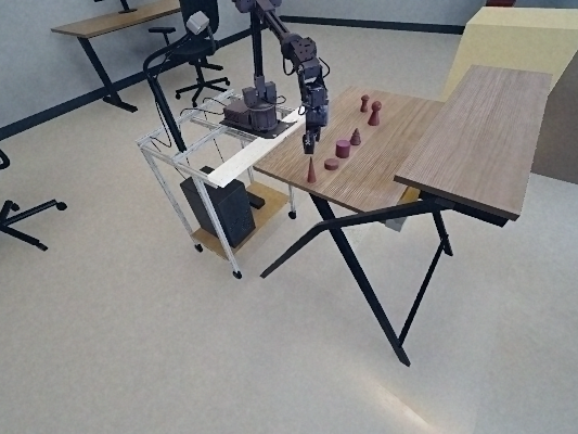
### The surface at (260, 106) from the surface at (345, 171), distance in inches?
14.1 inches

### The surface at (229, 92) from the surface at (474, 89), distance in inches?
36.6 inches

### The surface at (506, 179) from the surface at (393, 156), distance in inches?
12.3 inches

